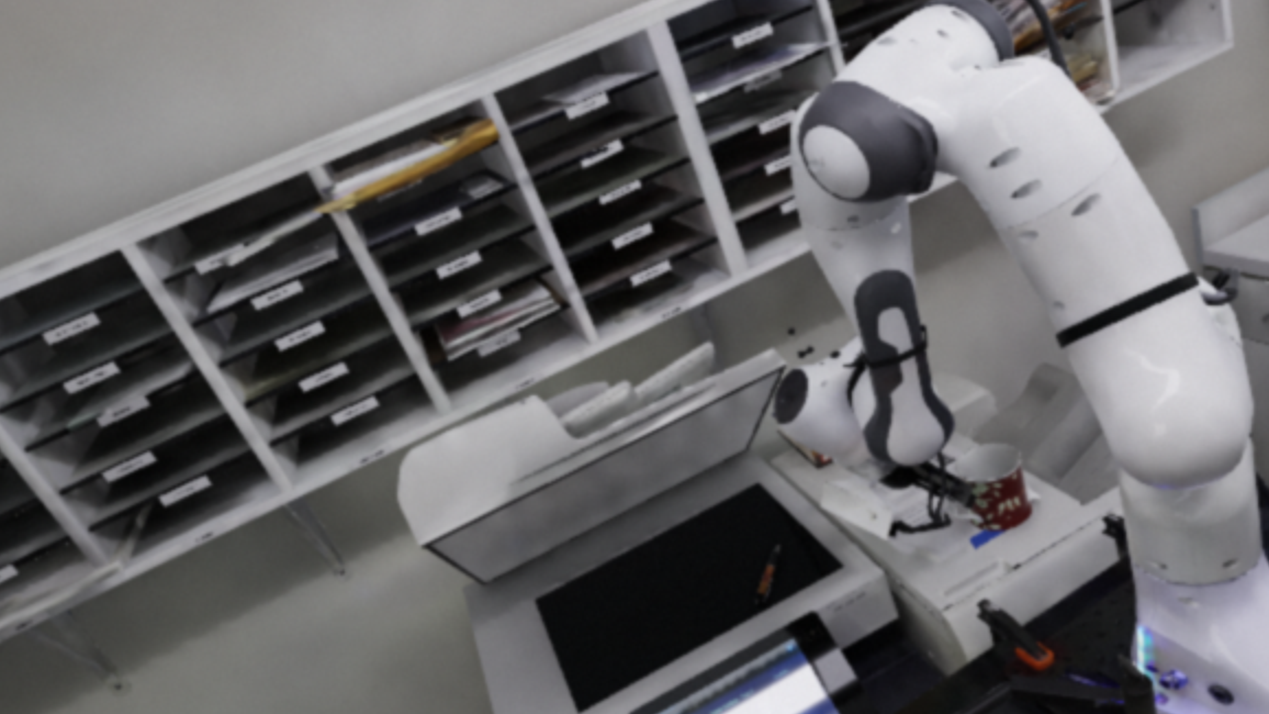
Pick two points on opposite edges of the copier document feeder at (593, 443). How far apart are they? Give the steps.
Physical size ~ 54.3 cm
Endpoints: (414, 533), (777, 352)
Size in pixels = sqrt((777 - 414)**2 + (533 - 352)**2) = 406 px
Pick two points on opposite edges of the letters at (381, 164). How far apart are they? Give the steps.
Physical size ~ 16.5 cm
Endpoints: (322, 192), (432, 142)
Size in pixels = sqrt((432 - 322)**2 + (192 - 142)**2) = 121 px
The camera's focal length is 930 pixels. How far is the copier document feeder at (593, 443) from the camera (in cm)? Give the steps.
Depth = focal length * physical size / size in pixels = 930 * 54.3 / 406 = 124.4 cm
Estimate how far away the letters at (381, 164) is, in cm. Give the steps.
Depth = focal length * physical size / size in pixels = 930 * 16.5 / 121 = 126.8 cm
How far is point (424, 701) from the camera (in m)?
1.84
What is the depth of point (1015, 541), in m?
1.31
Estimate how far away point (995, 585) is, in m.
1.25
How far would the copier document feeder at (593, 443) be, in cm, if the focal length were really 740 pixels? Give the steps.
Depth = focal length * physical size / size in pixels = 740 * 54.3 / 406 = 99.0 cm
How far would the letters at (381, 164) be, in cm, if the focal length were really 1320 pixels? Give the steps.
Depth = focal length * physical size / size in pixels = 1320 * 16.5 / 121 = 180.0 cm
